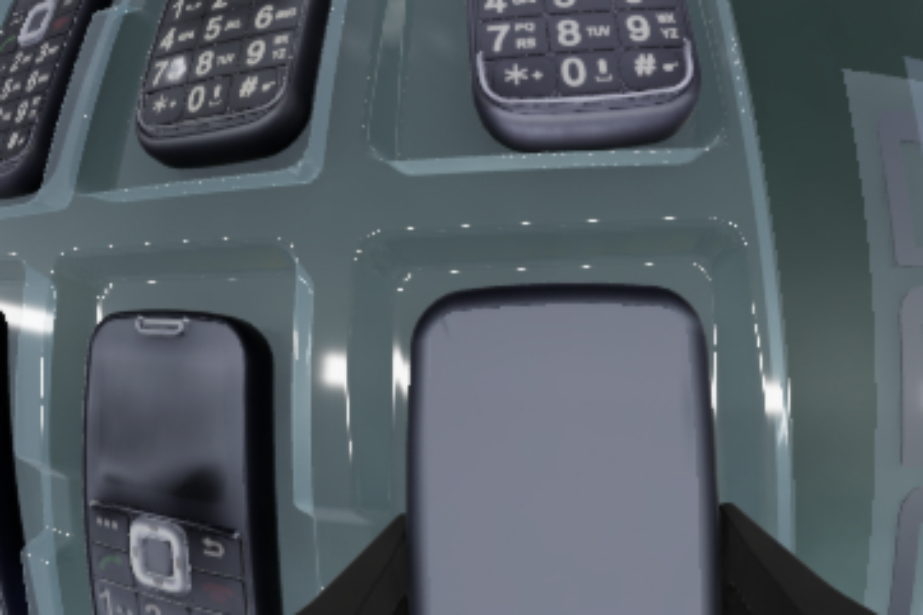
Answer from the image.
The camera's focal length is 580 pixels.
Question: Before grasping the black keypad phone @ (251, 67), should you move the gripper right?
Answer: no

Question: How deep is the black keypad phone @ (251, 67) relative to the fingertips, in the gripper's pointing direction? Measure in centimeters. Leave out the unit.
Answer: 6.3

